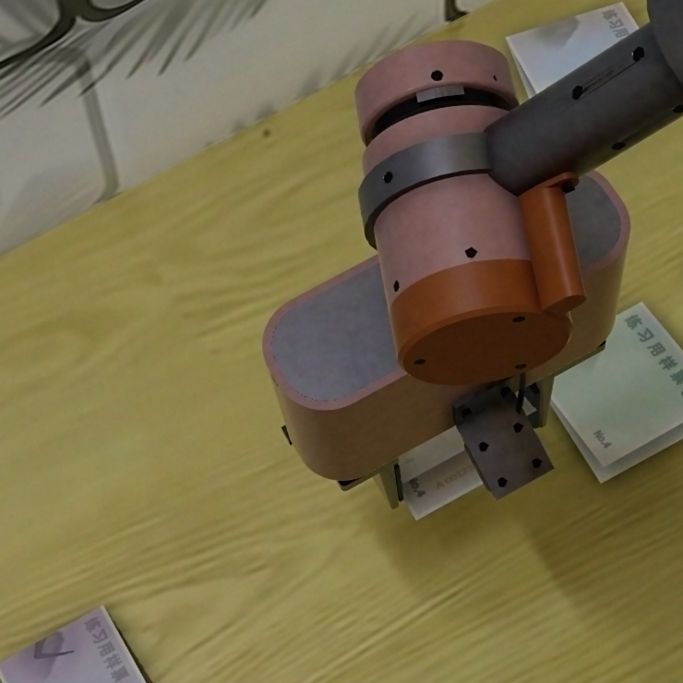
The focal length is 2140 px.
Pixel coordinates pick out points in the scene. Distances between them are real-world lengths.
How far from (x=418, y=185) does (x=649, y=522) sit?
0.427 m

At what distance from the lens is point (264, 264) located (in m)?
1.092

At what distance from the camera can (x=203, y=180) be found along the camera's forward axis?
1.114 m

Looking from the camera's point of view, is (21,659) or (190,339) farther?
(190,339)

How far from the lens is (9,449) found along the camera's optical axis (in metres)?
1.060

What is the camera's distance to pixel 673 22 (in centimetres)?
57.7

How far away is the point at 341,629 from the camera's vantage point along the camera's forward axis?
1011 millimetres

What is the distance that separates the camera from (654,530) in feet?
3.347

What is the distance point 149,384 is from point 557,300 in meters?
0.480

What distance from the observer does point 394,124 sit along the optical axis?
0.656m

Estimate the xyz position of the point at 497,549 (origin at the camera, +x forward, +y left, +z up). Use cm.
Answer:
(102.2, -7.5, -10.0)

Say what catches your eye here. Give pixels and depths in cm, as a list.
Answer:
- light green banknote (653, 399): 103.0 cm

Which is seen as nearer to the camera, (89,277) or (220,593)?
(220,593)

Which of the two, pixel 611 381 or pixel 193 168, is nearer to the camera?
pixel 611 381

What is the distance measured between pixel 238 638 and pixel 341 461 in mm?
209

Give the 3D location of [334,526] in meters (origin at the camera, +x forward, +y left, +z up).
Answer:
(1.032, 0.003, -0.089)

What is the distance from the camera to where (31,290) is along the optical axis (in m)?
1.095

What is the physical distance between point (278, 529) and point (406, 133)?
0.421 m
